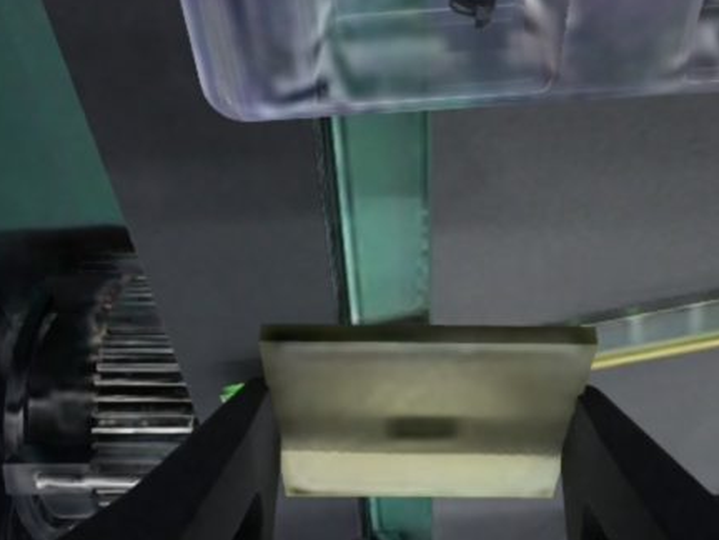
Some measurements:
- between the surface at (100, 5) and the green memory stick located at (643, 342) which is further from camera
= green memory stick located at (643, 342)
- Check which of the surface at (202, 302) and the surface at (570, 464) is farther from the camera.
= surface at (202, 302)
- Please identify which of the surface at (47, 394) and the surface at (478, 367) is nearest the camera.
= surface at (478, 367)
